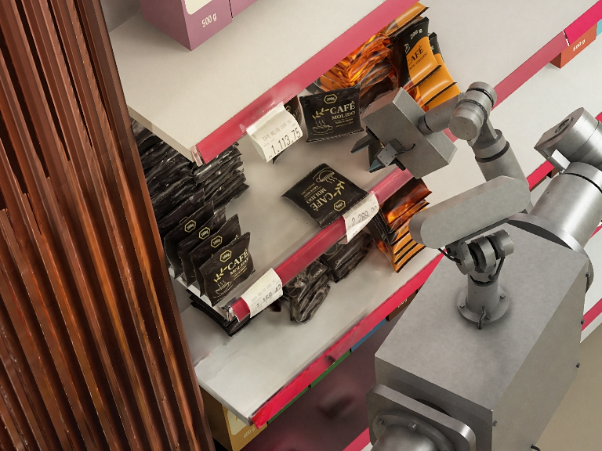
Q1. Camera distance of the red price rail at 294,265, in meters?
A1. 2.65 meters

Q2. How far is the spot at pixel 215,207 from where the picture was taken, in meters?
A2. 2.71 meters

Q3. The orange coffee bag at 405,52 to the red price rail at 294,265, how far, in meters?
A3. 0.48 meters

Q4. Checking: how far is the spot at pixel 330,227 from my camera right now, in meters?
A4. 2.69 meters

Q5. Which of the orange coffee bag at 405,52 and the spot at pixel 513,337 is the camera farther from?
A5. The orange coffee bag at 405,52

